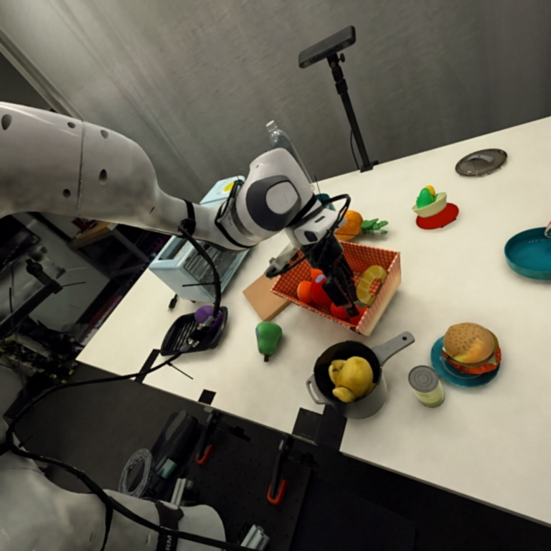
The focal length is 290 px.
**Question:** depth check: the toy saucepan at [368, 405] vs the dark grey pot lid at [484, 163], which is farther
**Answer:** dark grey pot lid

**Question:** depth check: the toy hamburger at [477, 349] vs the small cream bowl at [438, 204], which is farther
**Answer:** small cream bowl

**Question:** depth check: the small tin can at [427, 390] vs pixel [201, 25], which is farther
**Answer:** pixel [201, 25]

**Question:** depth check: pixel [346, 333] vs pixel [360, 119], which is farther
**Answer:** pixel [360, 119]

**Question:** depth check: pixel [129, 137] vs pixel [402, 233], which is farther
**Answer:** pixel [129, 137]

